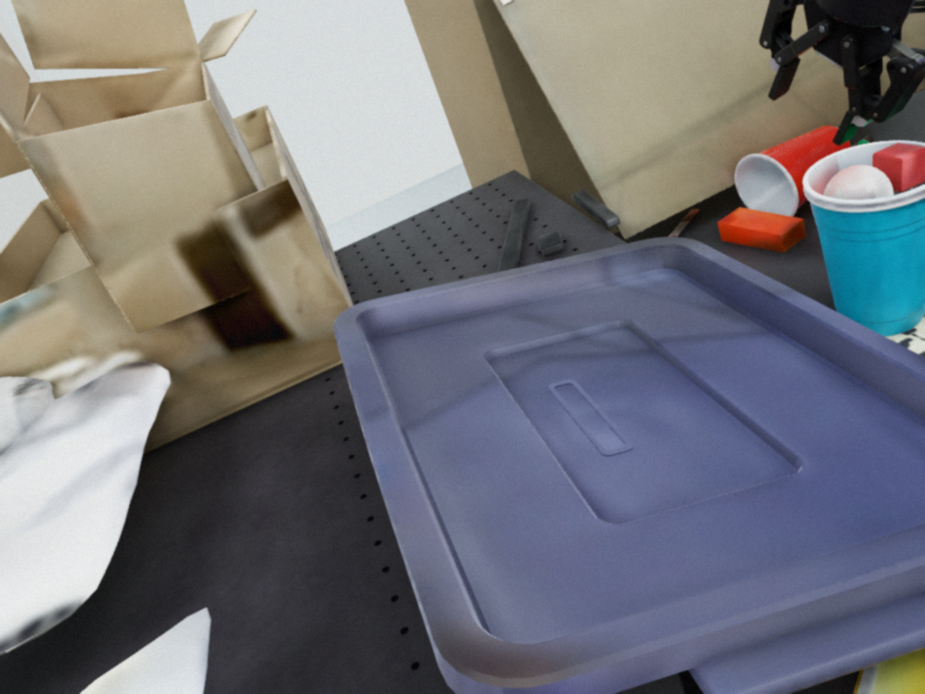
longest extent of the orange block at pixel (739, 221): 8.2 cm
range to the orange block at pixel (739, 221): 78.9 cm
